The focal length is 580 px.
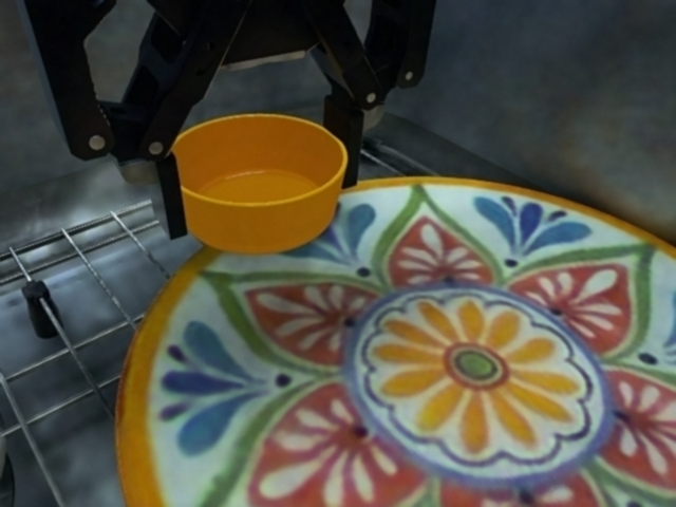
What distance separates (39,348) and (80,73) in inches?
6.42

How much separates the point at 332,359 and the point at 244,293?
51mm

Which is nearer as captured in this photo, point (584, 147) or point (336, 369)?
point (336, 369)

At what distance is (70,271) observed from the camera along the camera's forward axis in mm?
316

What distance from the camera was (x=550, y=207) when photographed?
309 millimetres

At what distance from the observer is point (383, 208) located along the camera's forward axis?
30.7cm

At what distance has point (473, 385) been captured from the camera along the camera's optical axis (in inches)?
8.89

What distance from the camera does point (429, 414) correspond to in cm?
21.4

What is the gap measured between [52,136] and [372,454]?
0.241 meters

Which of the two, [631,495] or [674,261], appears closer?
[631,495]

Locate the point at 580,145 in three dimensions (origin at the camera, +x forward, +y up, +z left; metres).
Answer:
(0.309, 0.057, -0.129)

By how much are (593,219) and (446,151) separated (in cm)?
11.2

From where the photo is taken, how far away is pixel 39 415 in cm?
22.1

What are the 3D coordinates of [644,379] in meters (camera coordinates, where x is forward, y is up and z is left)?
(0.231, -0.050, -0.122)

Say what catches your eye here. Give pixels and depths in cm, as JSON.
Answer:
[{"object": "sink grid", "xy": [43, 326], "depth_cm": 27.9}]

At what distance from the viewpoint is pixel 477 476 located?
19.5 centimetres

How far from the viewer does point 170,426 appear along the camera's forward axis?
19.8cm

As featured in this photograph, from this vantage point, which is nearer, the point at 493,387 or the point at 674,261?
the point at 493,387
